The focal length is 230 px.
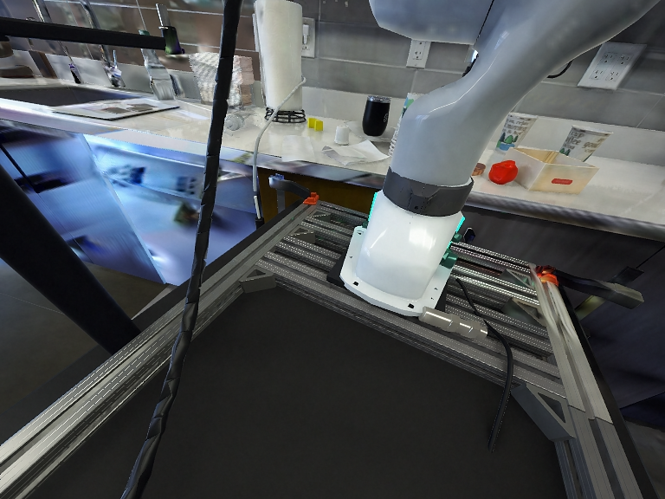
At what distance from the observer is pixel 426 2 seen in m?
0.211

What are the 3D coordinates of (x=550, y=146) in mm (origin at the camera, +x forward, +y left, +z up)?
(909, -873, 411)

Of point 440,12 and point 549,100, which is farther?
point 549,100

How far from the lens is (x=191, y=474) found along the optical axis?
202mm

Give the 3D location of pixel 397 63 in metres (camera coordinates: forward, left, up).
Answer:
(0.879, -0.254, 0.721)

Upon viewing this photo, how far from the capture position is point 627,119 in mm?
814

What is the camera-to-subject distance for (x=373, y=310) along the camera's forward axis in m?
0.314

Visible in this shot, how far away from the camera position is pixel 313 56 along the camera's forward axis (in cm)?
92.8

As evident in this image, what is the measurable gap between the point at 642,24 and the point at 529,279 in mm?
994

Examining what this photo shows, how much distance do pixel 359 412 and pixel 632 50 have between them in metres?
1.309

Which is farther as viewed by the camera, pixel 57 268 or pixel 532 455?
pixel 532 455

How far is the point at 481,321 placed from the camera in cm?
31.2

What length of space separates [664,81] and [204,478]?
1.516m

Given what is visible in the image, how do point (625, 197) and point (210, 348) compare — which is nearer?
point (210, 348)

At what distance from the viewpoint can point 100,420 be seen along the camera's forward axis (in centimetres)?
22.0

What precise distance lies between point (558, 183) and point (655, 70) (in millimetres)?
694

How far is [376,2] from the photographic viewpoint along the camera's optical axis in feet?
0.757
